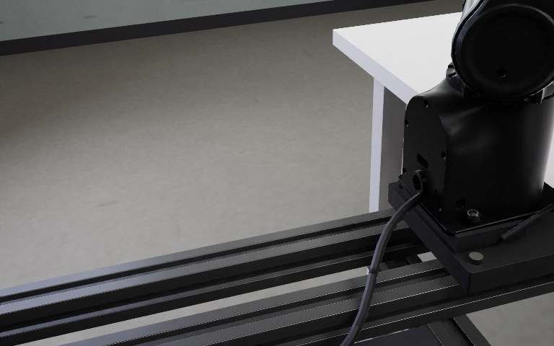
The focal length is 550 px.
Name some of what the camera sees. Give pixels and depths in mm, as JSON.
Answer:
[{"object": "wire", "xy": [365, 303], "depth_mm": 350}]

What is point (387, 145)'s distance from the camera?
87.9 centimetres

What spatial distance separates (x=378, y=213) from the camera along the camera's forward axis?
44.9 cm

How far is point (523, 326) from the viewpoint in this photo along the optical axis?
4.207 ft

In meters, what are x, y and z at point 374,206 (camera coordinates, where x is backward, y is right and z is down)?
(-0.952, 0.171, 0.059)

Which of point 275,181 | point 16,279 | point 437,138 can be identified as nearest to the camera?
point 437,138

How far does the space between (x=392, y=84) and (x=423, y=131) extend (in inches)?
13.83

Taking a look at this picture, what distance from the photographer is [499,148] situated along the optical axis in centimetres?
34.7

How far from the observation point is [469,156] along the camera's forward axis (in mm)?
346

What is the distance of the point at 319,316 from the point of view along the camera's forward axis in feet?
1.147

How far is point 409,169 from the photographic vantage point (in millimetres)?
400

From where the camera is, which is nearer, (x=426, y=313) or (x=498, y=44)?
(x=498, y=44)

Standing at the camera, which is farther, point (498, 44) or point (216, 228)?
point (216, 228)

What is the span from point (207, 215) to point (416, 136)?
1424 millimetres

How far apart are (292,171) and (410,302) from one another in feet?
5.271

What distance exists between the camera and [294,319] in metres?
0.349

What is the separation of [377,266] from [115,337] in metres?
0.175

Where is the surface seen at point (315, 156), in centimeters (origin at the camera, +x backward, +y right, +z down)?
(-206.1, 14.6, -6.4)
